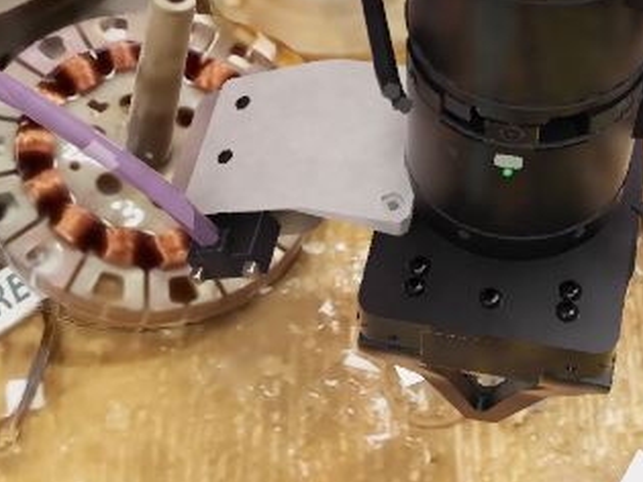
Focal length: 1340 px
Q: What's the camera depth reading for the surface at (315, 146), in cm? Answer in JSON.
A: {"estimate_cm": 36.5}
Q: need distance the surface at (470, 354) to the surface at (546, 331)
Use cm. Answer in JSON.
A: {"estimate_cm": 2.1}
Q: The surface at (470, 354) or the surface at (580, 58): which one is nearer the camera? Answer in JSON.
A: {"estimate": "surface at (580, 58)"}
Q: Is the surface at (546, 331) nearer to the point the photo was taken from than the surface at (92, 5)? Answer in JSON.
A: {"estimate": true}
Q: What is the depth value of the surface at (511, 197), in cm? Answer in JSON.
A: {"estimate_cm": 32.1}
